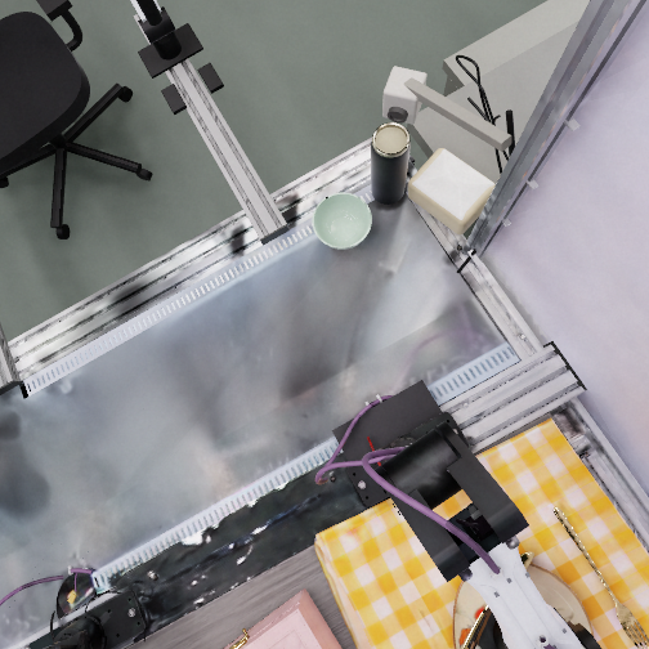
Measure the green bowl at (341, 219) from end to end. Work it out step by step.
Actual size: about 10.9 cm
Edge pixels: (321, 240), (363, 199)
Size in pixels = sqrt((363 - 321)^2 + (240 - 199)^2) = 59 px
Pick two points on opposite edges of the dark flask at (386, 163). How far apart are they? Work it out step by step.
Actual size: about 6.0 cm
Edge pixels: (371, 163), (407, 163)
Size in pixels = 407 - 371 = 36 px
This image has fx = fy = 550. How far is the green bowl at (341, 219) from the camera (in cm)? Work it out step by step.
Depth = focal length * actual size / size in pixels = 550 * 10.9 / 59 = 101.6 cm
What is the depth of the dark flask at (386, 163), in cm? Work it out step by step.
Depth = focal length * actual size / size in pixels = 550 * 6.0 / 36 = 91.7 cm
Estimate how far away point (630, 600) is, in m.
0.829
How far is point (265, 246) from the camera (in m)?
1.098
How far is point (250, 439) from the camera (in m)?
0.997
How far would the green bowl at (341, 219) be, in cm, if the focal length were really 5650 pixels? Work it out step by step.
Depth = focal length * actual size / size in pixels = 5650 * 10.9 / 59 = 1043.8 cm
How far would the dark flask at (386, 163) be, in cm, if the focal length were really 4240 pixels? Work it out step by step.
Depth = focal length * actual size / size in pixels = 4240 * 6.0 / 36 = 706.7 cm
